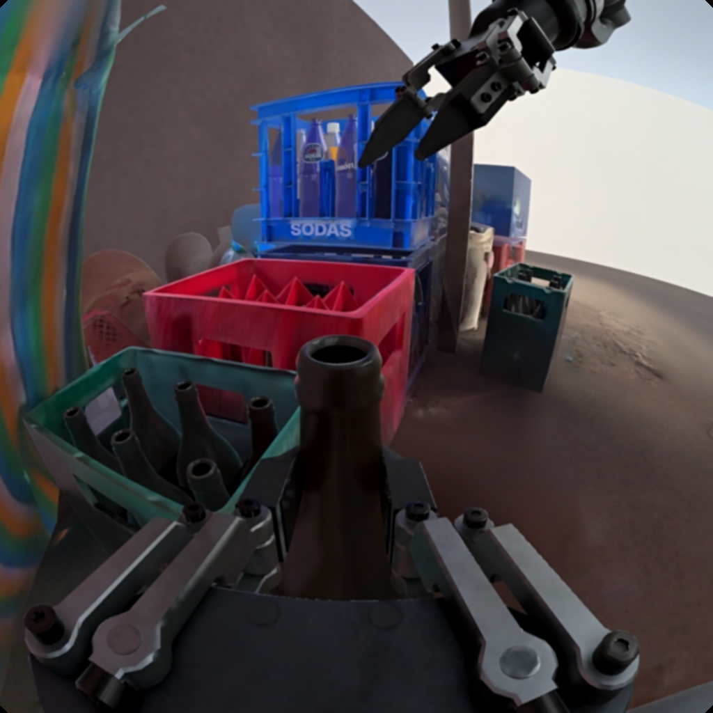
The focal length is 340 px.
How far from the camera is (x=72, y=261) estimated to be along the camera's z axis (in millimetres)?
276

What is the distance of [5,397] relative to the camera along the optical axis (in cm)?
22.2

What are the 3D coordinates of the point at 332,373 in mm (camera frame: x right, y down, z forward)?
(-7, 5, 93)

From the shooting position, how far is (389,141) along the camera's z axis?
187 millimetres

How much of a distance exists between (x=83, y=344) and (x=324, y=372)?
430 millimetres

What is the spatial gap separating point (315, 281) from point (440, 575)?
716 millimetres

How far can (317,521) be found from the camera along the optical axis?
0.116 metres

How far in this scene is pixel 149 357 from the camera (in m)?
0.414

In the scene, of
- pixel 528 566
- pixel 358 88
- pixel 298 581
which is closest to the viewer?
pixel 528 566

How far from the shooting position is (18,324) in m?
0.229

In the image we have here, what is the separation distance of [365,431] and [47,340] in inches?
15.39

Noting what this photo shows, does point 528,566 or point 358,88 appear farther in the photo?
point 358,88

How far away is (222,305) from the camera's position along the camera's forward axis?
458 millimetres

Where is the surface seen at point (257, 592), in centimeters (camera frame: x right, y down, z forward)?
(-2.4, 5.6, 6.6)

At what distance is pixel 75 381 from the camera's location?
0.331 meters

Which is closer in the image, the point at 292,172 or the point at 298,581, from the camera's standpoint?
the point at 298,581

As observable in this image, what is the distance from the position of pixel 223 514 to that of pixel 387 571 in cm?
9.1
